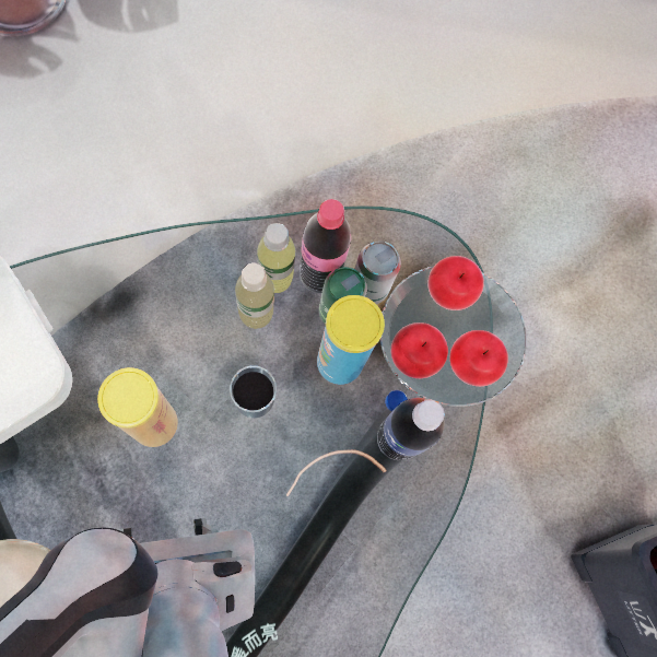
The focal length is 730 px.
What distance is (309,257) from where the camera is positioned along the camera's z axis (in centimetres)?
94.8

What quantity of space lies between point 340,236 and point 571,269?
0.795 meters

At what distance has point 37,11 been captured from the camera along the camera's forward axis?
1.579m

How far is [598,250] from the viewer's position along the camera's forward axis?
1.553 meters

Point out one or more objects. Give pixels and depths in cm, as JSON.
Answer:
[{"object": "red apple", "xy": [466, 277], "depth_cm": 102.0}]

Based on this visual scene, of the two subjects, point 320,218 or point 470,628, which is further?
point 470,628

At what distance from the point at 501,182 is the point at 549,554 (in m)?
0.753

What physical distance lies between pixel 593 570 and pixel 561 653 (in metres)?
0.167

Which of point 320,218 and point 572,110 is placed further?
point 572,110

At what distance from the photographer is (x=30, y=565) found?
93.5 cm

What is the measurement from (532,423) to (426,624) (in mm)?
421

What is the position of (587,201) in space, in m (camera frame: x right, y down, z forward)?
(0.543, -0.270, 1.583)

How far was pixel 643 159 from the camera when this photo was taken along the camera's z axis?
5.323 ft

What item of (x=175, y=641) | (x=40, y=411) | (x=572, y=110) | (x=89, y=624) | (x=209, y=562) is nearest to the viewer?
(x=89, y=624)

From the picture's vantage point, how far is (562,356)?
1482 millimetres

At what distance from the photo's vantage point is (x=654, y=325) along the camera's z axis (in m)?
1.516

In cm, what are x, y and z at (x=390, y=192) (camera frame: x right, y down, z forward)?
(12.9, -28.9, 155.5)

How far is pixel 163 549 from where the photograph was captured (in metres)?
0.830
